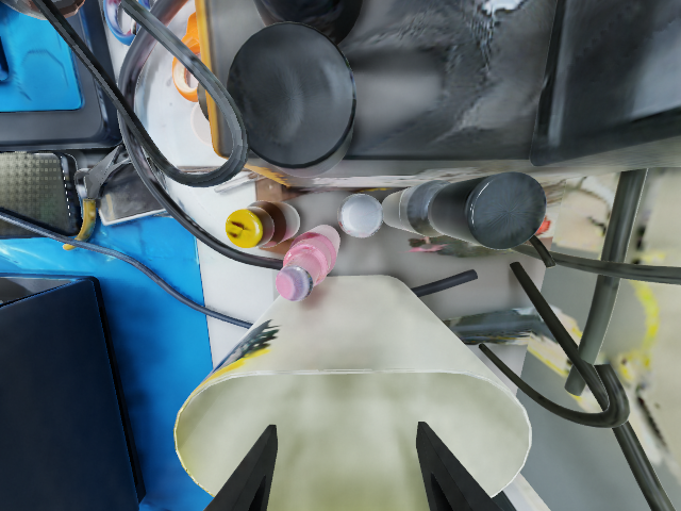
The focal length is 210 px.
> Which one is deeper in the image, the pliers located at (x=109, y=166) or the pink bottle located at (x=326, y=241)? Answer in a sentence.
Of the pair the pink bottle located at (x=326, y=241) and the pliers located at (x=109, y=166), the one farther out is the pliers.
> How far does the camera sit from point (x=219, y=445)? A rough figure will do. Answer in a sentence.
Point (x=219, y=445) is at a depth of 12 centimetres.
> How far into the scene is point (x=299, y=457), counting from the camera? A rough figure will do. Answer in a sentence.
The camera is separated from point (x=299, y=457) by 13 centimetres.
> Farther one, point (x=370, y=22) or the white capped bottle located at (x=365, y=210)? Answer in a sentence.
Comparing the white capped bottle located at (x=365, y=210) and point (x=370, y=22), the more distant object is the white capped bottle located at (x=365, y=210).
